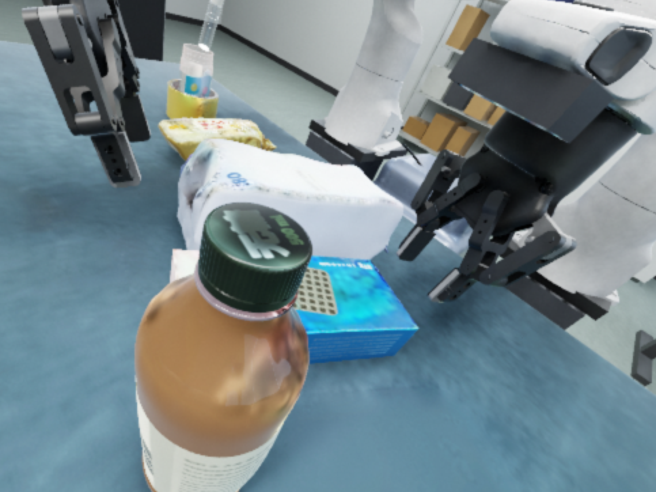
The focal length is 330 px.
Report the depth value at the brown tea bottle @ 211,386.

8.4 cm.

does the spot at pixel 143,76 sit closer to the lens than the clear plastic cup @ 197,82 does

Nope.

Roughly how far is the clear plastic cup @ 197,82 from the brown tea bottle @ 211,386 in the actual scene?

61.9 cm.

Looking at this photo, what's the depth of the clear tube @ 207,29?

54.1 cm.

